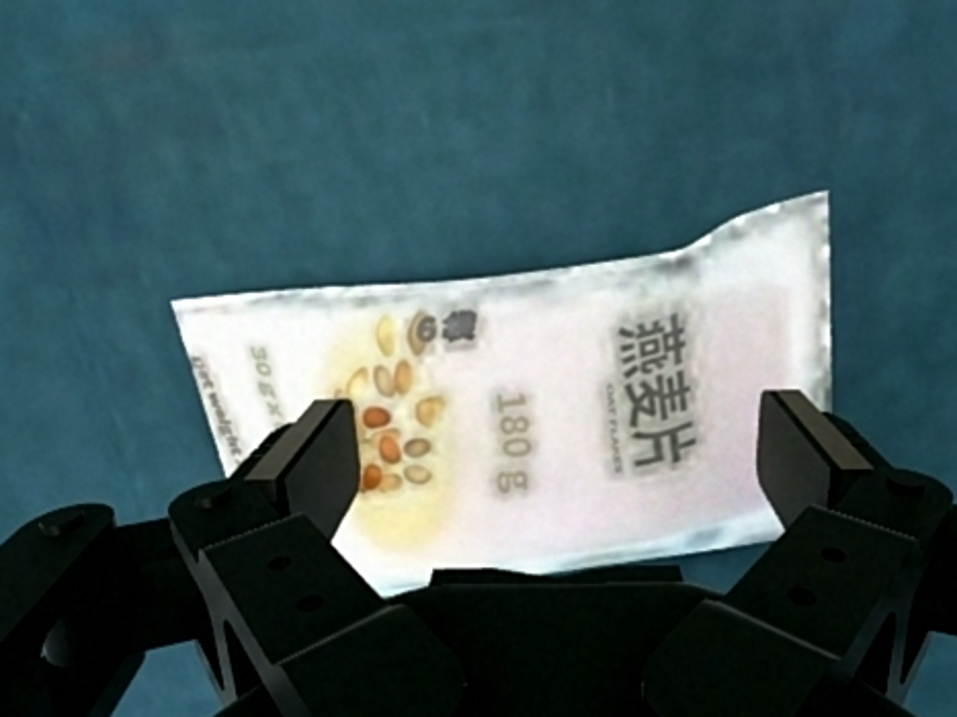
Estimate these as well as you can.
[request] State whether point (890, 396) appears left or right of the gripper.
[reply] Right
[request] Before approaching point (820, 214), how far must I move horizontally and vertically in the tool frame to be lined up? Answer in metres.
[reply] Right 0.082 metres, then up 0.037 metres
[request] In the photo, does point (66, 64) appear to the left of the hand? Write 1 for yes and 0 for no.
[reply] 1
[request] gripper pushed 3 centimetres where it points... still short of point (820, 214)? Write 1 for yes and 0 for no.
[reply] 1
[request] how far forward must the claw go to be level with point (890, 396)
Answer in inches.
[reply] 3.0 inches
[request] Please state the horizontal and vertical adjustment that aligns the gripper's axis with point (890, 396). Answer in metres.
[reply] Right 0.113 metres, then down 0.024 metres
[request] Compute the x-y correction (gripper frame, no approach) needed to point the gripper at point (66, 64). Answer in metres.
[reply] Left 0.146 metres, then up 0.081 metres
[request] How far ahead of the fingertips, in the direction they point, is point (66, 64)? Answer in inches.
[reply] 2.9 inches
